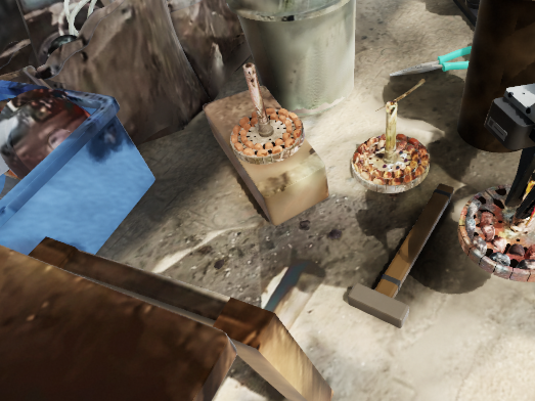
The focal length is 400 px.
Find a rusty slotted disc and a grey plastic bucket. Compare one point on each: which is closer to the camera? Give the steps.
Rusty slotted disc: at (533, 247), depth ≈ 41.5 cm
Grey plastic bucket: at (285, 33), depth ≈ 67.3 cm
Depths: 41.5 < 67.3
Closer: rusty slotted disc
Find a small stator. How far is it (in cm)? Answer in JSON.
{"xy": [407, 158], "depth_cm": 69.0}
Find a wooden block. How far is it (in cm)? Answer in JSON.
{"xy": [301, 174], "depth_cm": 61.8}
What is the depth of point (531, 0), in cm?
49.9
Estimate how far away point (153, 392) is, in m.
0.263
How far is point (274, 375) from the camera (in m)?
0.371
